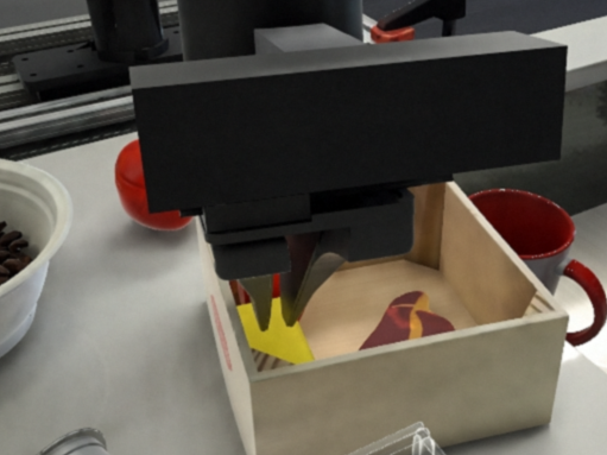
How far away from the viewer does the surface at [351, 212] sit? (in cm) about 21.7 cm
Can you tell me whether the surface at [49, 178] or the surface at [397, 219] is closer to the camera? the surface at [397, 219]
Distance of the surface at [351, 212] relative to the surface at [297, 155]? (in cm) about 6.2 cm
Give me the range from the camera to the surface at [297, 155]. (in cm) about 15.8 cm
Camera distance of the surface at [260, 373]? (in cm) about 28.8 cm
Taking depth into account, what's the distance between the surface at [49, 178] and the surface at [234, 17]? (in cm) about 23.5 cm
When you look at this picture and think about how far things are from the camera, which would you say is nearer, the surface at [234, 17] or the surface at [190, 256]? the surface at [234, 17]
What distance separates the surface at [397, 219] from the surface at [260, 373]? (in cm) about 9.7 cm
